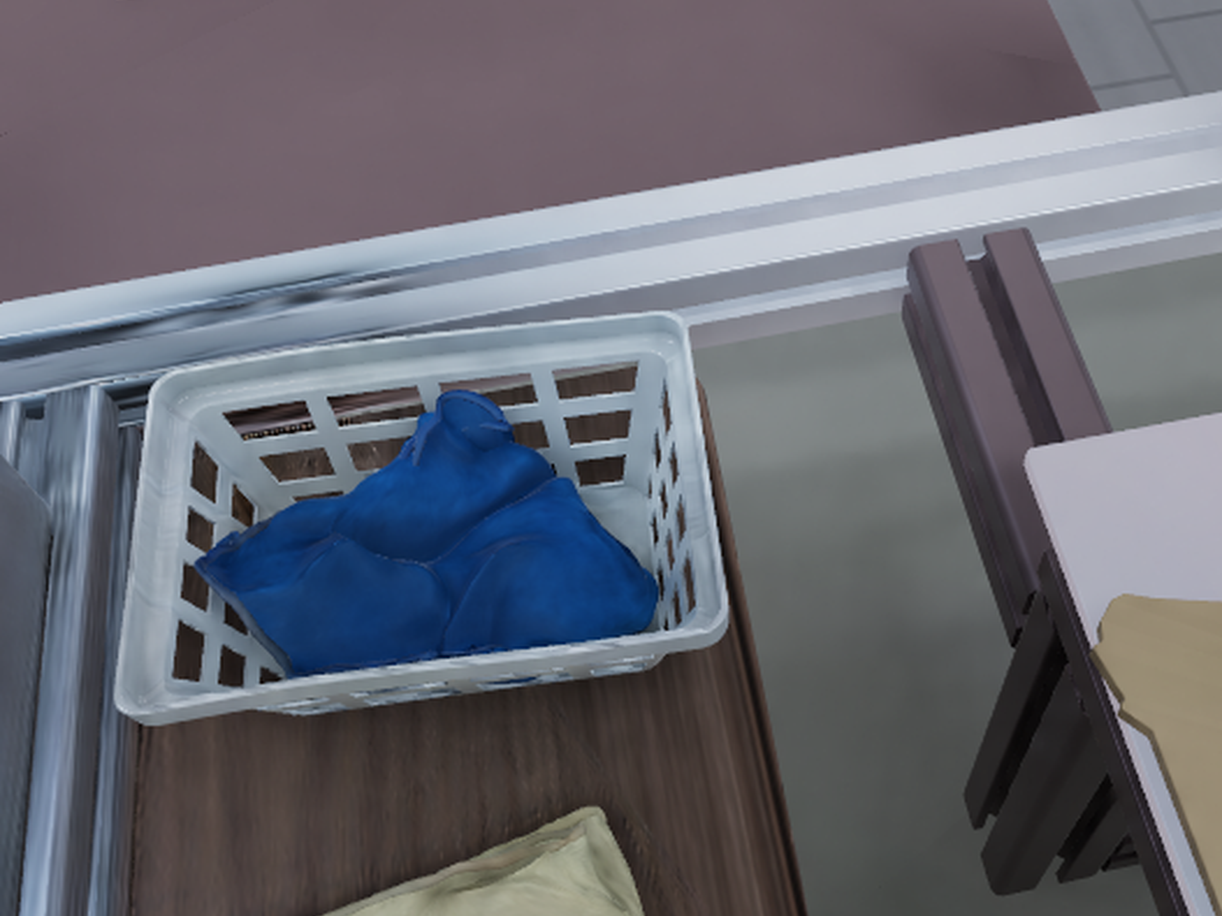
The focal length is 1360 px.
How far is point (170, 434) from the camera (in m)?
0.37
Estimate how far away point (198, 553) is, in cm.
36.0
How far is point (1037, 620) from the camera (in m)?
0.36
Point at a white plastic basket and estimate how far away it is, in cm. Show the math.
Pixel: (198, 395)
Endpoints: (129, 555), (709, 478)
Apparent span = √((709 - 129)² + (555 - 478)²) = 585 px
Actual span ≈ 14.9 cm
Distance = focal length · actual span / apparent span = 1360 · 14.9 / 585 = 34.6 cm
